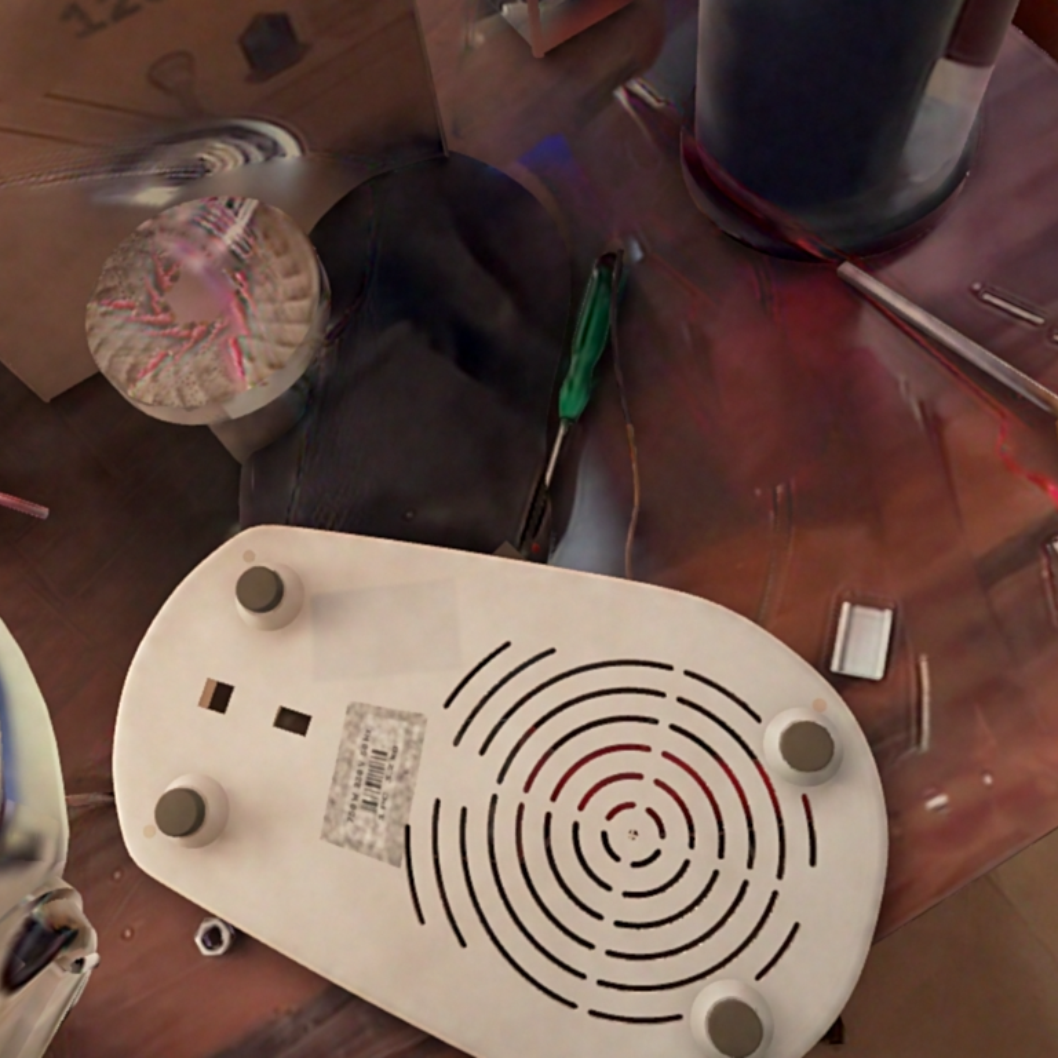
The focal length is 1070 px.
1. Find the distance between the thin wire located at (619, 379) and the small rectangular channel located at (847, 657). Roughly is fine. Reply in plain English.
That's roughly 0.14 meters.
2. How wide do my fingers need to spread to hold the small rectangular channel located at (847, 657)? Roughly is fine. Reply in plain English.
Roughly 0.02 meters.
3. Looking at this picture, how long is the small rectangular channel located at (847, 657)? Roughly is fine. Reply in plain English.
It comes to about 0.03 meters.
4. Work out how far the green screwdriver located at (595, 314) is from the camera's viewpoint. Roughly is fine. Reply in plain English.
Roughly 0.45 meters from the viewpoint.
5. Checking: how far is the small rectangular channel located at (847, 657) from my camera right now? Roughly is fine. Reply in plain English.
Roughly 0.39 meters.
